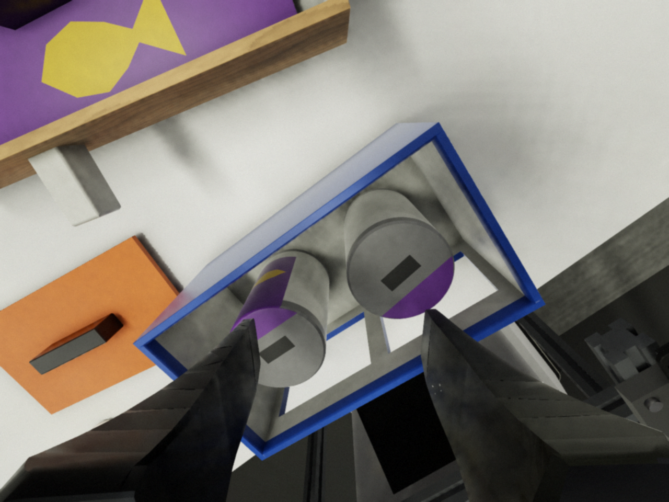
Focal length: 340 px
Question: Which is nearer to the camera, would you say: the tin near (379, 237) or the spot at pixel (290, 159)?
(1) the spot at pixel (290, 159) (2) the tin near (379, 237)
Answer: (2)

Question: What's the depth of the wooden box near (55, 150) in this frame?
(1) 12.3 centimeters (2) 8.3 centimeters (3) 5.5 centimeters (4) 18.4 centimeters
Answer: (1)

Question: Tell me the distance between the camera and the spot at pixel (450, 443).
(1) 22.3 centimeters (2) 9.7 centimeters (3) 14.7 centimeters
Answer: (2)

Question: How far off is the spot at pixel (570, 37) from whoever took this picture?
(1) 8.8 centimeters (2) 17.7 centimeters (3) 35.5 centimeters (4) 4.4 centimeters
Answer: (2)

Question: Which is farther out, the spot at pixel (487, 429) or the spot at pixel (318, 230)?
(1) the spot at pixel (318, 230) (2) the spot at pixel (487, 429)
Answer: (1)

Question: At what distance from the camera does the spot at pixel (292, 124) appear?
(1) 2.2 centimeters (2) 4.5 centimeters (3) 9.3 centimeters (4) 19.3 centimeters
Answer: (4)

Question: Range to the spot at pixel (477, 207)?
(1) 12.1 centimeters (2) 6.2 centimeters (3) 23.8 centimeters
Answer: (1)

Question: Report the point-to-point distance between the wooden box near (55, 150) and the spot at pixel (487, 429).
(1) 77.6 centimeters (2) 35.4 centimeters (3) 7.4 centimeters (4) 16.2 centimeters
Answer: (4)

